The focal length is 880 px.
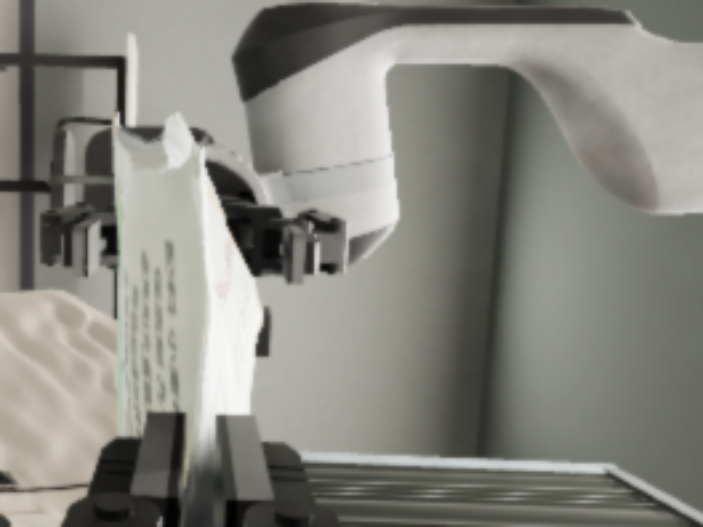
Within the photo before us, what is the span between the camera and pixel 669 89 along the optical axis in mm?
597

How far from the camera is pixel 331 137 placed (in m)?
0.579

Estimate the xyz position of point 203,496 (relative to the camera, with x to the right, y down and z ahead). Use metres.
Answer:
(-0.025, 0.038, 0.141)

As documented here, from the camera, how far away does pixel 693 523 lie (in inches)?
61.27

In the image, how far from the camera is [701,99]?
596 mm

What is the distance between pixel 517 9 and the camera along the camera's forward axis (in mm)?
597

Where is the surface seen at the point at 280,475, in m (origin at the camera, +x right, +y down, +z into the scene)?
(-0.012, 0.033, 0.136)

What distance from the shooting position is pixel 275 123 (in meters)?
0.583

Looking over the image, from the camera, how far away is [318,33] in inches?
22.31

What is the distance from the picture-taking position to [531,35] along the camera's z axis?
59.9cm

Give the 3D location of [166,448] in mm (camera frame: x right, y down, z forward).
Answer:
(-29, 29, 132)

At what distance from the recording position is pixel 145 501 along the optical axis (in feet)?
0.364
